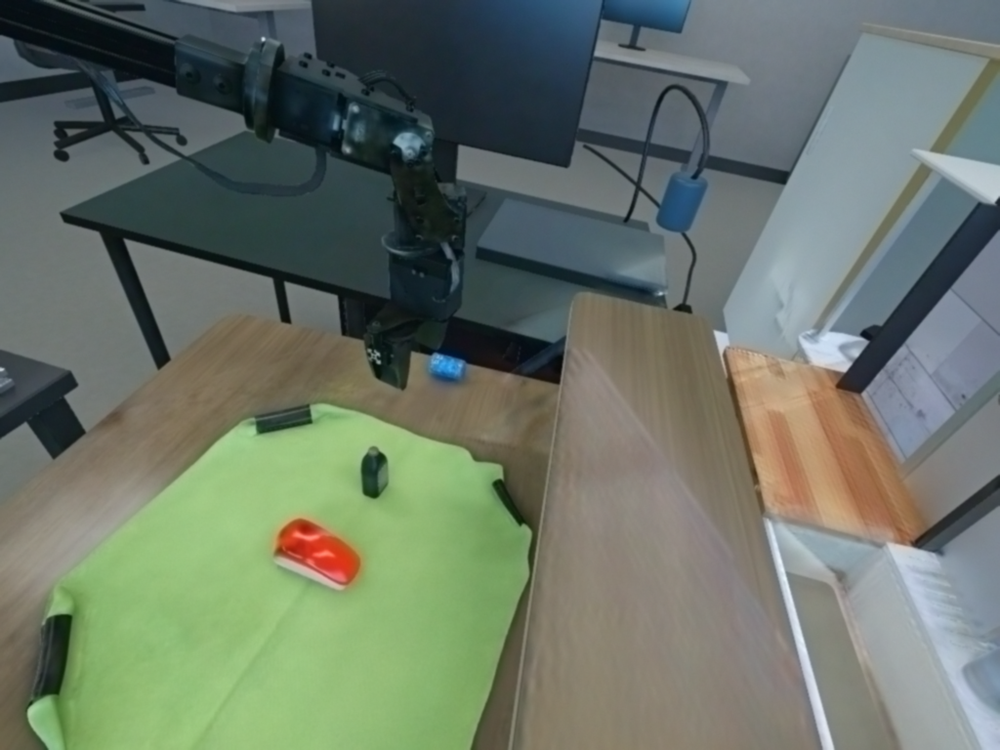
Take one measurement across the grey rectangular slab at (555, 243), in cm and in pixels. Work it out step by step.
Actual size ≈ 36.0 cm
Edge pixels: (487, 226), (666, 271)
Size in pixels = √((666 - 487)² + (271 - 226)²) = 185 px
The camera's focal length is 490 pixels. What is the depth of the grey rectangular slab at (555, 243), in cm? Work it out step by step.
Depth = focal length × actual size / size in pixels = 490 × 36.0 / 185 = 95.4 cm
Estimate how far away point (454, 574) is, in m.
0.359
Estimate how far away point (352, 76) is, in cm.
28.0
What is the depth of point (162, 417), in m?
0.437
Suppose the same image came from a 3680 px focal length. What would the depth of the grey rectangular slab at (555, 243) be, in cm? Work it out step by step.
Depth = focal length × actual size / size in pixels = 3680 × 36.0 / 185 = 716.1 cm
